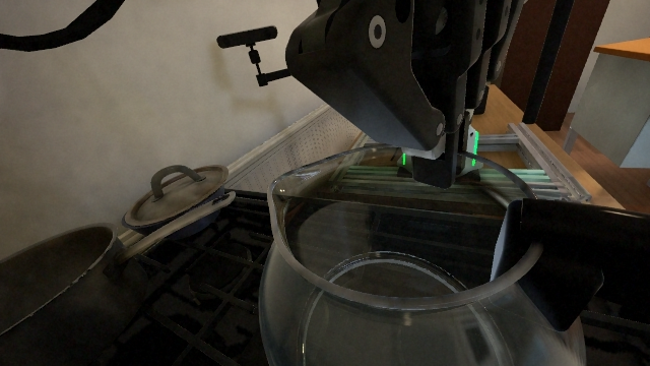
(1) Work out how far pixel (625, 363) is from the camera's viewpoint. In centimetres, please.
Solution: About 19.9 centimetres
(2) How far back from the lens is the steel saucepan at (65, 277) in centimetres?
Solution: About 31.5 centimetres
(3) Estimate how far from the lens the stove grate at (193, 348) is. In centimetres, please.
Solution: About 22.7 centimetres
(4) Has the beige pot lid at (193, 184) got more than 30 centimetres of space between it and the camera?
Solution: Yes
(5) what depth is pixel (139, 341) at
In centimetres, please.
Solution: About 31.1 centimetres
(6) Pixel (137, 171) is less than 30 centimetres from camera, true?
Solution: No
